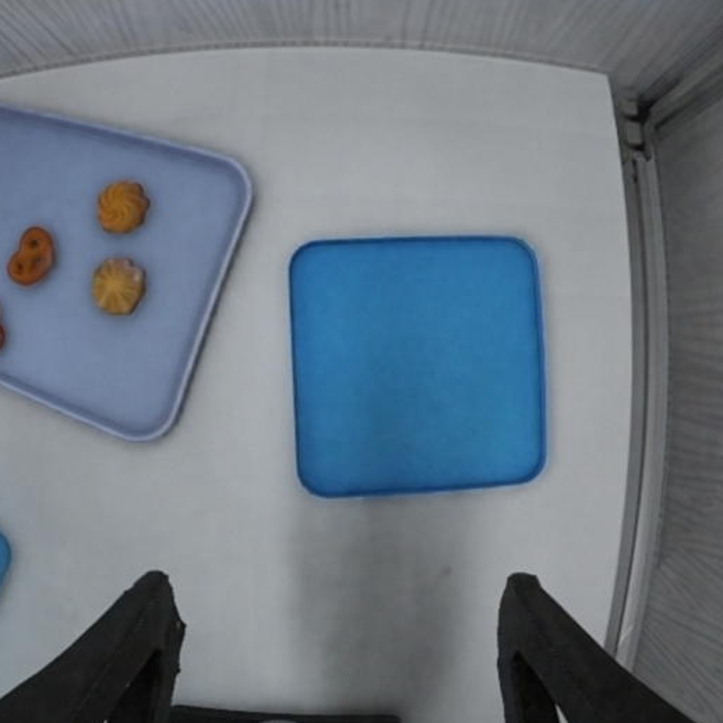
What's the range from the camera to the orange swirl cookie at (126, 210)? No need to be exact.
37 cm

please estimate depth for point (60, 525)
No need to be exact.
38 cm

Is point (574, 229) at less than 16 cm from the camera?
no

I want to know how far the brown pretzel cookie at (25, 277) is from the camera. No need to be exact.
36 cm

